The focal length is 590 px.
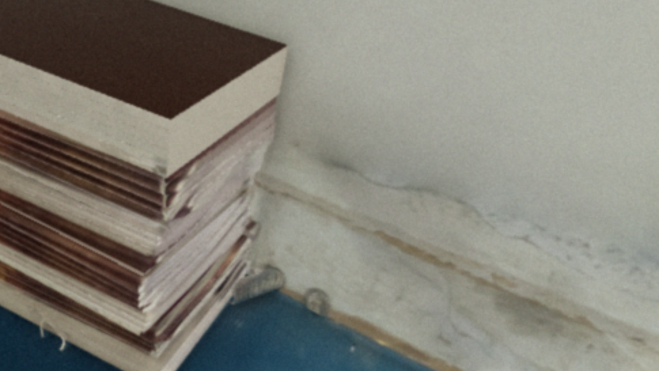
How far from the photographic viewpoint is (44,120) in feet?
1.571

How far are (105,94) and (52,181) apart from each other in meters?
0.134

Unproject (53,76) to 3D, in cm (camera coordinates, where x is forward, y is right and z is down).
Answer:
(44.9, -21.7, -8.5)

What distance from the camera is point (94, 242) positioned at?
53.2 centimetres

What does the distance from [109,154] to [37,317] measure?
0.909ft

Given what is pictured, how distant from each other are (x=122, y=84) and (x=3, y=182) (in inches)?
7.60

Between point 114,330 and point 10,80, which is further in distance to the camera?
point 114,330

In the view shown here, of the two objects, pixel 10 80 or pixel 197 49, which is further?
pixel 197 49

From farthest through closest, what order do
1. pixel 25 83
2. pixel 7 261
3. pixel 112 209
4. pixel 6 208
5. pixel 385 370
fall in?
pixel 385 370, pixel 7 261, pixel 6 208, pixel 112 209, pixel 25 83

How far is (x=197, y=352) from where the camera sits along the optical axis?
0.668 metres

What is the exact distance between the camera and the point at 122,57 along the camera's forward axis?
49.3 centimetres

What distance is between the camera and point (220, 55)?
1.743 ft

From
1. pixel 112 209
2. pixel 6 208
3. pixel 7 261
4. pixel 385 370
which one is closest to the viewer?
pixel 112 209

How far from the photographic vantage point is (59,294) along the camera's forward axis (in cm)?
59.2

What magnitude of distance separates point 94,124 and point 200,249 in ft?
0.622

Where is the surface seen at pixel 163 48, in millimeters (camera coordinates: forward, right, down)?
(521, -149, -123)

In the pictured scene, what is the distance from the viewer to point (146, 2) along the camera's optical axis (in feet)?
1.964

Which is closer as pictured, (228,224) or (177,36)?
(177,36)

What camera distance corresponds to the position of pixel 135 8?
580mm

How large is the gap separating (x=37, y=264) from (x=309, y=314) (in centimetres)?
33.3

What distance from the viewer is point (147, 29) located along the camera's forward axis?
1.794ft

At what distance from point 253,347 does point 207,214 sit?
7.62 inches

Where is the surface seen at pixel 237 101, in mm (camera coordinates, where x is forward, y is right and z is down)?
(522, -83, -75)
